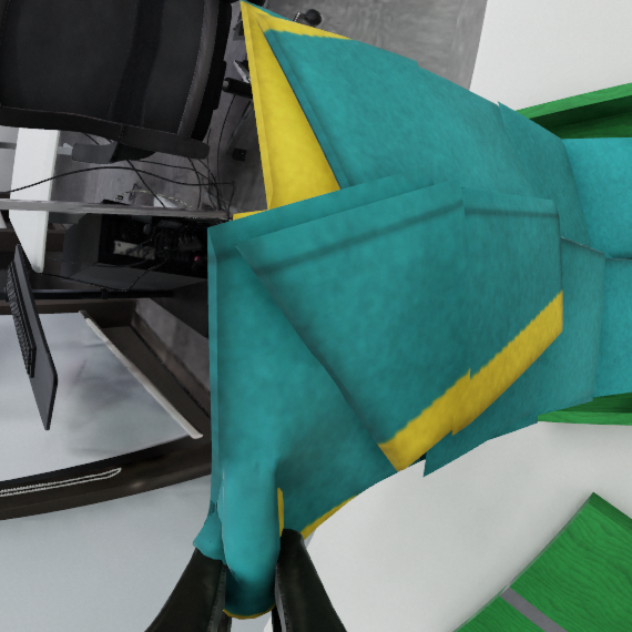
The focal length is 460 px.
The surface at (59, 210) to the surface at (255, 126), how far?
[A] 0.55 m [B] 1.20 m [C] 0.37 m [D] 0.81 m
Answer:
D
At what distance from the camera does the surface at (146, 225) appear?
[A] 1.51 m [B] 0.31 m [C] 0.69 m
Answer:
A
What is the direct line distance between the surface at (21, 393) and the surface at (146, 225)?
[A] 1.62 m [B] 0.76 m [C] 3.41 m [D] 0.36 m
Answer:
B
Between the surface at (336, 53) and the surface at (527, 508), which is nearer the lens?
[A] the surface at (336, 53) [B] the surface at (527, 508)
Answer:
A
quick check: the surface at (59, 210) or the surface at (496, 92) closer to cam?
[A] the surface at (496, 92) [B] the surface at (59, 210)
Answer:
A
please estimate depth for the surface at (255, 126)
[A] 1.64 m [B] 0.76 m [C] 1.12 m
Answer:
A
